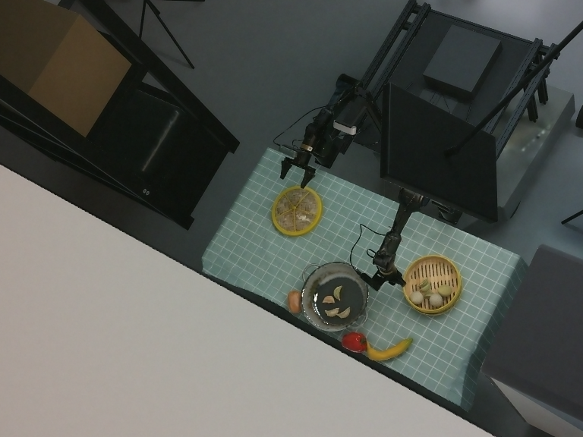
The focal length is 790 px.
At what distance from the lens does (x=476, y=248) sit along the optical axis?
9.729 feet

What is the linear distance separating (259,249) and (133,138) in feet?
3.718

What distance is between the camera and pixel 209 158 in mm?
4361

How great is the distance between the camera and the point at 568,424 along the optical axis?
2.467 m

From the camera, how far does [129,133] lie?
405.8cm

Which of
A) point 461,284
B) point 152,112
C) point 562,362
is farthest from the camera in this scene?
point 152,112

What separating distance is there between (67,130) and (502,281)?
1.898 meters

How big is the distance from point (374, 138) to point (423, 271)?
644 millimetres

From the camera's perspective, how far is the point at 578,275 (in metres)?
2.112

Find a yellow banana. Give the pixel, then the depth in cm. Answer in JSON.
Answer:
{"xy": [380, 355], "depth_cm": 291.7}

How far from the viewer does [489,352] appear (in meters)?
2.126

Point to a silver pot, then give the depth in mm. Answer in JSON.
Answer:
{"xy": [311, 309], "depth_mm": 3100}

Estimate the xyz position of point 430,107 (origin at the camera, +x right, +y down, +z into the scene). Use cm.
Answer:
(38.4, -30.6, 215.8)

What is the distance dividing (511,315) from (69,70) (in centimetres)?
213.8

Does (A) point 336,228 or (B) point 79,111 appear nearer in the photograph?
(A) point 336,228

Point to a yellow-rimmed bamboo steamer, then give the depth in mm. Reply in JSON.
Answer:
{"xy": [451, 265], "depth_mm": 2952}

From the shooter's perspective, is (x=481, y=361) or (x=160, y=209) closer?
(x=481, y=361)

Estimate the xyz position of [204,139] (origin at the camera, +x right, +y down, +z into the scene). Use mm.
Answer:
(-485, -443, 4417)

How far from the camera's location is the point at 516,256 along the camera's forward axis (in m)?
2.900

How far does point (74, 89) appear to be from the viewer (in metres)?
3.399
